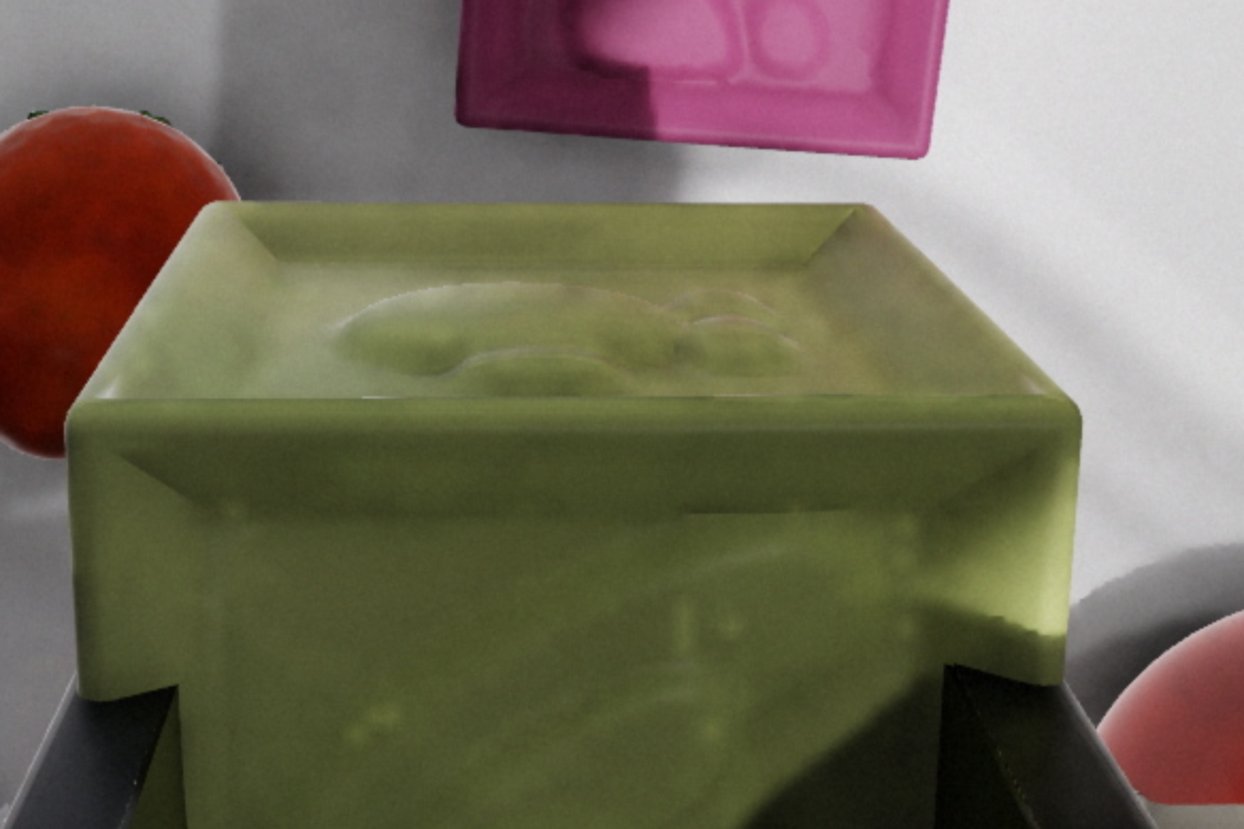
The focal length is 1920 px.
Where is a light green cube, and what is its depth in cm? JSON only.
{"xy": [733, 425], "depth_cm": 10.1}
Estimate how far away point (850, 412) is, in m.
0.101
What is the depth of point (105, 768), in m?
0.097
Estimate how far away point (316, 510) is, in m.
0.105
